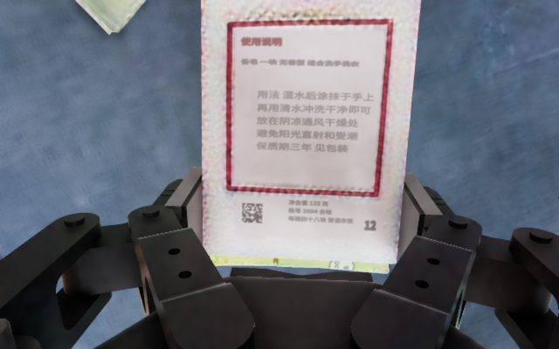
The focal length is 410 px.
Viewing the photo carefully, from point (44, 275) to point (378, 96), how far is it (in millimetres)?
102

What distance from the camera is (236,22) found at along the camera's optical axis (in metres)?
0.125

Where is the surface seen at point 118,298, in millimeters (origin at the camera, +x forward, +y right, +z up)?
(303, -120, -93)

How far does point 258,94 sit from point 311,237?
51 mm

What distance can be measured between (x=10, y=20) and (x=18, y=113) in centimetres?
6.2

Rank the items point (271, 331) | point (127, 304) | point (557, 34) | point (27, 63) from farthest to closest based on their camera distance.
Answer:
point (127, 304)
point (27, 63)
point (557, 34)
point (271, 331)

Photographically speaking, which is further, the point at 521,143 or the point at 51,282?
the point at 521,143

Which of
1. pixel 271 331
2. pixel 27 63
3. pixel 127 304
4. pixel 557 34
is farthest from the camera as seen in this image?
pixel 127 304

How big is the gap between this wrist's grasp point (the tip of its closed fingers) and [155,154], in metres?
0.159

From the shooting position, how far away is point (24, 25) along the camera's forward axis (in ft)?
0.891

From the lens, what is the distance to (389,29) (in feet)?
0.407

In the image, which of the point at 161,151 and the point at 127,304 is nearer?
the point at 161,151

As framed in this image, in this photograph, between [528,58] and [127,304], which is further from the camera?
[127,304]

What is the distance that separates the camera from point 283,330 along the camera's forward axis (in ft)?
0.236

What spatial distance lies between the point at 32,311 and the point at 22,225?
255 millimetres

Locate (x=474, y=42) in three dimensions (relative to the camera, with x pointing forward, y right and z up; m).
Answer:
(0.254, 0.122, 0.083)

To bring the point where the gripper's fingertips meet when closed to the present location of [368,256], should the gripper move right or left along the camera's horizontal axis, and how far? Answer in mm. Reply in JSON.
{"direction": "right", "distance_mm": 22}

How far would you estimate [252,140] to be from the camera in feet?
0.433

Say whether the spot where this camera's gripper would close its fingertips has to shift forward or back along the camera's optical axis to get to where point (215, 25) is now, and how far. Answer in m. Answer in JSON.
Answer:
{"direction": "back", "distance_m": 0.029}

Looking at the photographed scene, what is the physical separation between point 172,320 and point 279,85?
0.085 metres

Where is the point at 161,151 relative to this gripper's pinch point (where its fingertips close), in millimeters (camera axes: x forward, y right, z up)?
(125, -90, 23)

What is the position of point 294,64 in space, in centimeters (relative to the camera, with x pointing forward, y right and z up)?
(12.7, 0.5, 3.4)

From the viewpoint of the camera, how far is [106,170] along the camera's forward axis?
286 mm

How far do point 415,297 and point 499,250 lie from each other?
0.155 feet

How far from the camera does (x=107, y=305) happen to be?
304mm

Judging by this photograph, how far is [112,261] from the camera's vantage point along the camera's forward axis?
0.350 feet

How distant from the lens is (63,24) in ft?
0.885
